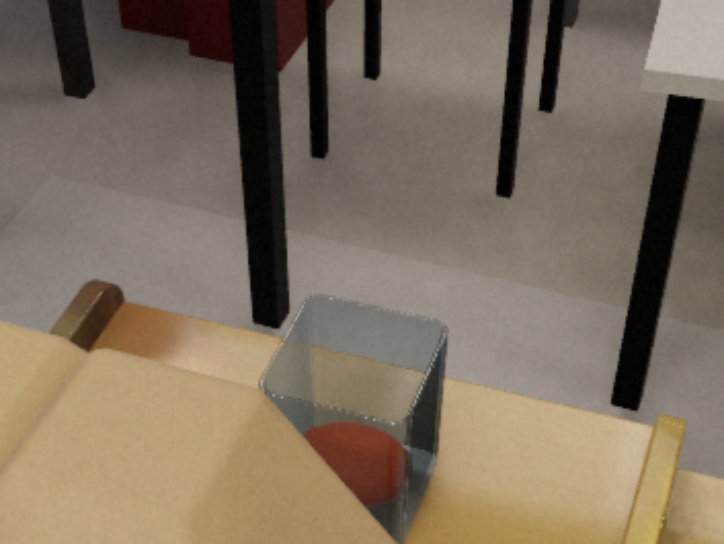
Euclidean pixel (251, 460)–pixel (113, 259) (millimeters): 1949
pixel (507, 411) depth value (millimeters): 600
3D dist pixel (148, 284) to pixel (300, 440) (millimeters): 1873
pixel (148, 284) distance to camera (millimeters): 2207
pixel (300, 440) camera range (millimeters): 364
depth of pixel (113, 259) (millimeters): 2255
